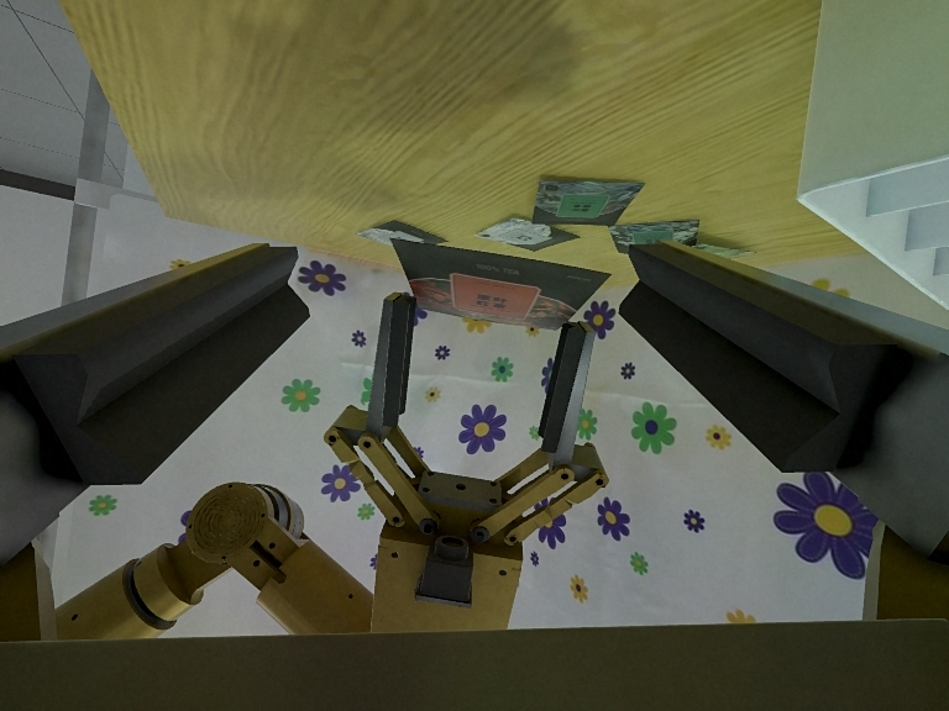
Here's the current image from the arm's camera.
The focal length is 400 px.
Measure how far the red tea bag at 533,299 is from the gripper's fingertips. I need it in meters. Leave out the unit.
0.053
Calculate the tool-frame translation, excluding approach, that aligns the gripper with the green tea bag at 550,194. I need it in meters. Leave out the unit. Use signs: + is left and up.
-0.069, 0.008
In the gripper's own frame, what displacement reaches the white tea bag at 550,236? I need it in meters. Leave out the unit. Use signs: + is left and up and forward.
-0.091, -0.040, 0.307
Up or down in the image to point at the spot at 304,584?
down
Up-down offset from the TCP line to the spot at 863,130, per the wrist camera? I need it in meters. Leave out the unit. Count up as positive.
0.039
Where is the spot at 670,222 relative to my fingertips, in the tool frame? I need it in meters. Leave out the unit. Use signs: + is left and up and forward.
-0.187, -0.019, 0.247
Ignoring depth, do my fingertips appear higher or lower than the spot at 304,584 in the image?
higher
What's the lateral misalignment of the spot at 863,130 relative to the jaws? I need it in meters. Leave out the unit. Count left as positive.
-0.126
